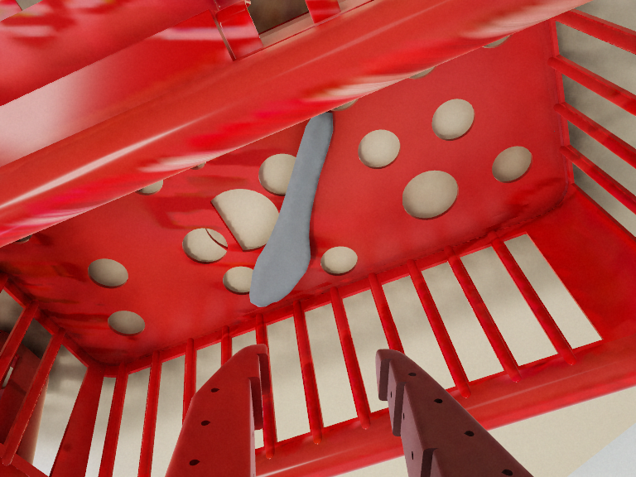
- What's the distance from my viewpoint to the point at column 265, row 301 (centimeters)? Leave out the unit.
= 19.8
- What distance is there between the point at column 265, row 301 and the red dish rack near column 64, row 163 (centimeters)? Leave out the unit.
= 11.4
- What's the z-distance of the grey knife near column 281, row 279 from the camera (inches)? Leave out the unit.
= 7.5
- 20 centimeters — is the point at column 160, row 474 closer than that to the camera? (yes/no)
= No
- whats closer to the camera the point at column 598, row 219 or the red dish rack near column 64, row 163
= red dish rack near column 64, row 163
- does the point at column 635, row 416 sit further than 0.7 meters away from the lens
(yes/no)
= No
